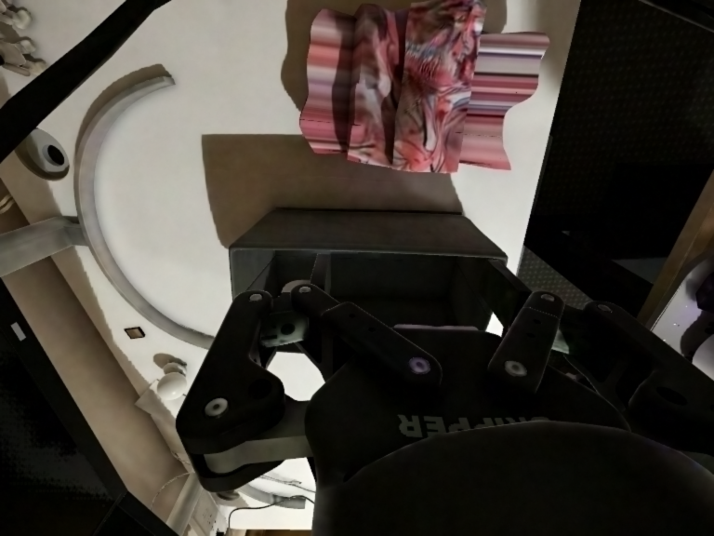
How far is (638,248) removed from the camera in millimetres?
1029

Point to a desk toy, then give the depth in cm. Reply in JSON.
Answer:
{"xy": [16, 56], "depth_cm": 29.6}

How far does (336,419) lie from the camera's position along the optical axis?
0.066 m

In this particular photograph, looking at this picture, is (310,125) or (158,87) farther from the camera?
(158,87)

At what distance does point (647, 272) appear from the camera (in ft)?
3.518

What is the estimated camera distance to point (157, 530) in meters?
0.438

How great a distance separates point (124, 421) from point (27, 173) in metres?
0.490

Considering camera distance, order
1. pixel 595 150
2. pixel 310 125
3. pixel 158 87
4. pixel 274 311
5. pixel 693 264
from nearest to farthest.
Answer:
1. pixel 274 311
2. pixel 310 125
3. pixel 158 87
4. pixel 693 264
5. pixel 595 150

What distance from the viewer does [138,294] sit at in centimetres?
46.9

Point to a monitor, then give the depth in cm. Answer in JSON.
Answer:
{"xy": [60, 448], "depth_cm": 30.1}

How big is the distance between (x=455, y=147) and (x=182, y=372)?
1.956 ft

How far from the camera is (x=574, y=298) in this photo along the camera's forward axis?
1383mm

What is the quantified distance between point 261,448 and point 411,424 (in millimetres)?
37

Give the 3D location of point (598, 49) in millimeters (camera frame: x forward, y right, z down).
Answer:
(926, 798, -721)

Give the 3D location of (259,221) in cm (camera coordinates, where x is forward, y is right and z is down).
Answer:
(34.7, -12.1, -5.7)

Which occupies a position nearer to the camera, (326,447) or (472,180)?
(326,447)

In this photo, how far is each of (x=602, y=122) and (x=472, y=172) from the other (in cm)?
107.7

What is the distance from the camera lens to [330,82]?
10.76 inches

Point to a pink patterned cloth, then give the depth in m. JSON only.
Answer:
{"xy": [381, 79], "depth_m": 0.236}

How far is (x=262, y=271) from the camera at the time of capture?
38.2cm
